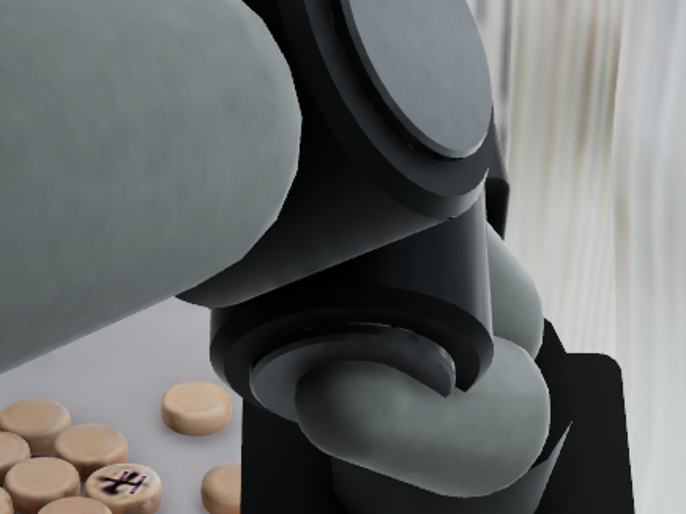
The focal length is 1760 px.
How far away from the viewer does pixel (508, 290) sit?
(A) 22.7 cm
(B) 40.2 cm
Answer: (B)
How far away from the viewer does pixel (226, 136) sit?
(A) 25.7 cm
(B) 10.7 cm
(C) 39.8 cm
(D) 16.6 cm
Answer: (A)
How far away from the viewer does pixel (208, 174) sit?
(A) 14.2 cm
(B) 4.4 cm
(C) 25.4 cm
(D) 7.9 cm
Answer: (C)
